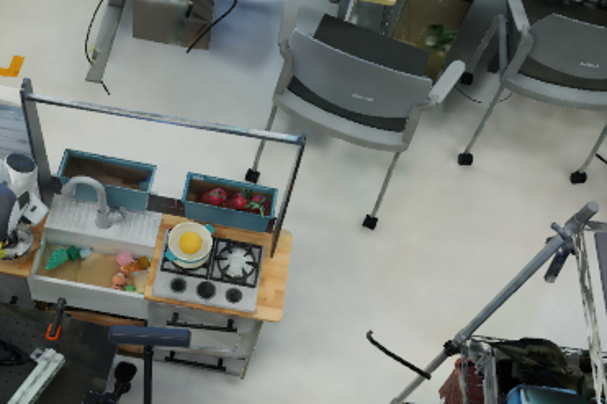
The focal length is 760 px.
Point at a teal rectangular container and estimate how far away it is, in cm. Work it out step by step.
Pixel: (203, 208)
Edges: (183, 194), (274, 211)
Size in pixels = sqrt((274 - 183)^2 + (211 - 194)^2) = 93 px
Real size ≈ 26.0 cm
Distance from the camera = focal length * real size / size in pixels = 760 * 26.0 / 93 = 212.5 cm
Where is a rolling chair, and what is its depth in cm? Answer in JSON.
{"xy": [540, 43], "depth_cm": 273.3}
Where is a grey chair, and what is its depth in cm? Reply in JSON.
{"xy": [346, 64], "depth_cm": 241.5}
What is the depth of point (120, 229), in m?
2.215
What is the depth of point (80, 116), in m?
3.087
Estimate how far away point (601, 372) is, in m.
1.361
